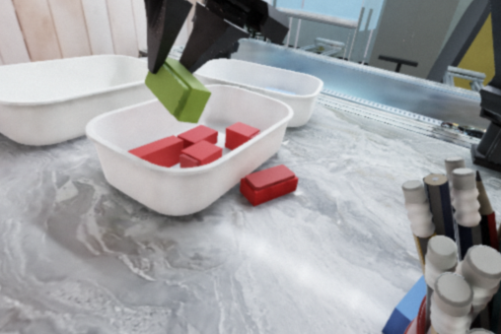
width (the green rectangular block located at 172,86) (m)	0.053
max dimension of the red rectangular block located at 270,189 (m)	0.067
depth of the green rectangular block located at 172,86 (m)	0.236
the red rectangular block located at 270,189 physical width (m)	0.037
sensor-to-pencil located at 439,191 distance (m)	0.096
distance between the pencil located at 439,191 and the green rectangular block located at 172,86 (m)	0.210
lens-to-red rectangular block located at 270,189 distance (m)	0.327
